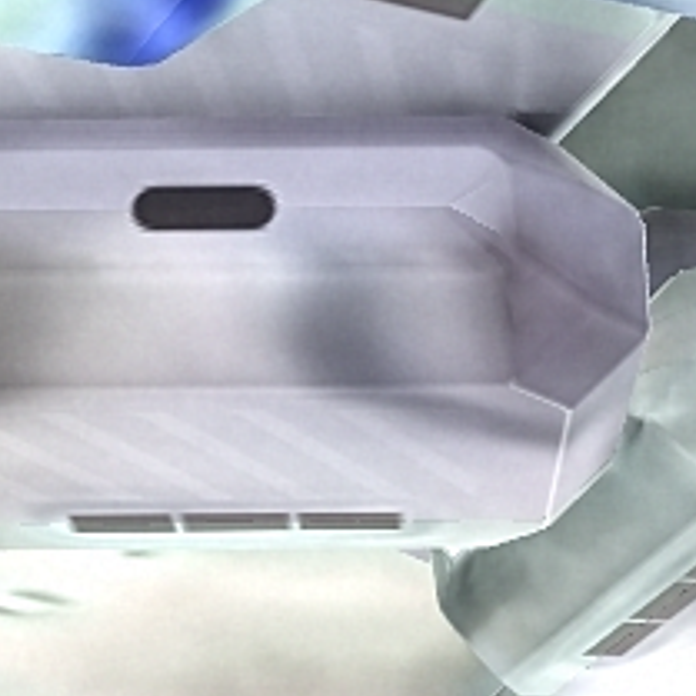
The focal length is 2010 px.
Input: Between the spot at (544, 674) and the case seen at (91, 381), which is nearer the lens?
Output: the case seen at (91, 381)
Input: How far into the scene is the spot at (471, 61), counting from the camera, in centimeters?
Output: around 13.1 cm
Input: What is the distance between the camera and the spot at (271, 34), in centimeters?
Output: around 12.8 cm
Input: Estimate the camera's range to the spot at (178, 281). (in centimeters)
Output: around 12.6 cm
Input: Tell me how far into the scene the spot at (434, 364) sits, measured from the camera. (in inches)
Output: around 5.0 in
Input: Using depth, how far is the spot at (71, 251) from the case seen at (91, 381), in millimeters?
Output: around 8 mm
